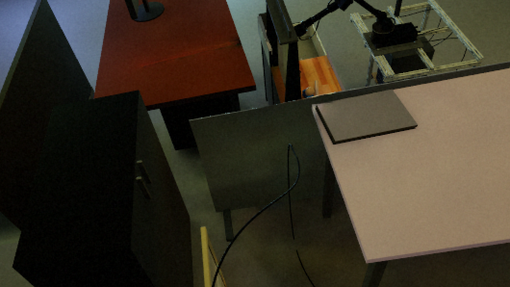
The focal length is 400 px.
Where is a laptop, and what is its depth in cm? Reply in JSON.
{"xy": [375, 109], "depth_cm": 152.7}
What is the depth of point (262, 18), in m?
2.239
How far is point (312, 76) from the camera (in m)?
1.975
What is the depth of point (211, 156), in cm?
190.5
